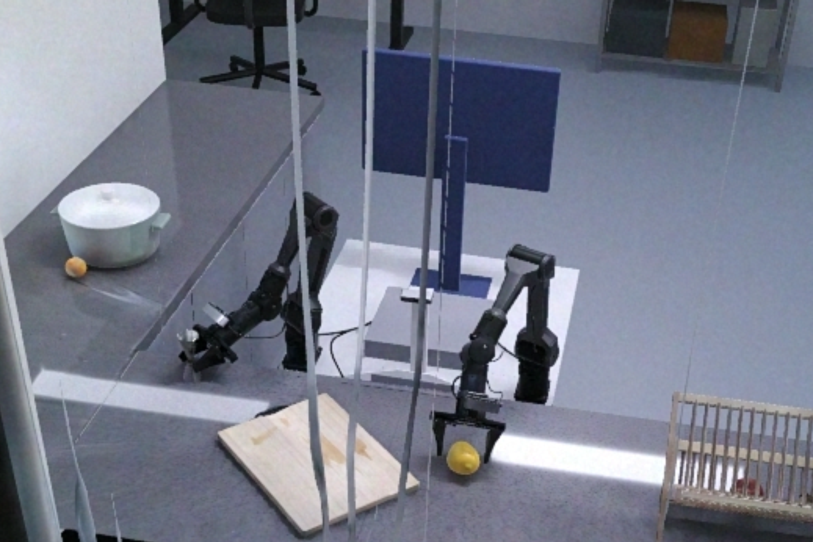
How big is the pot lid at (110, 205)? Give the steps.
Physical size ≈ 25.5 cm
Edge pixels: (59, 205), (159, 205)
Size in the image = 159 - 59 = 100 px
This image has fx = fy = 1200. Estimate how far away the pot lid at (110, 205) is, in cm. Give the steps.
Distance = focal length × physical size / size in the image = 1200 × 25.5 / 100 = 306.0 cm
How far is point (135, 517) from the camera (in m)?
2.380
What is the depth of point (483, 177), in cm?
312.4
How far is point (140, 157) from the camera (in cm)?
371.5
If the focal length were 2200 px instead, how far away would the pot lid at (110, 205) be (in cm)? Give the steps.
Distance = focal length × physical size / size in the image = 2200 × 25.5 / 100 = 561.0 cm
